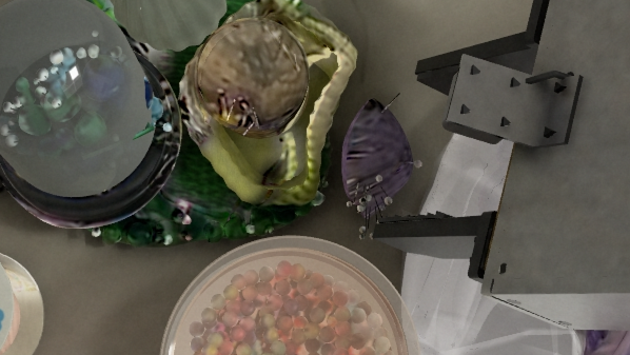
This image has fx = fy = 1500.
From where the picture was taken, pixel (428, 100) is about 0.717 meters away.
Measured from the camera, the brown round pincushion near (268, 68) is 0.670 meters away.
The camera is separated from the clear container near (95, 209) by 0.688 meters.
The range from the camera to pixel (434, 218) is 0.616 meters.
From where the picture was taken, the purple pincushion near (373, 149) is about 0.671 meters away.
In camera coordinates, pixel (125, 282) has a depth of 0.712 meters.
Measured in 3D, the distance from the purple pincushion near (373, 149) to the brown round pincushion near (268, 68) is 0.059 meters.
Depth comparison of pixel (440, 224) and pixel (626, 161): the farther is pixel (440, 224).
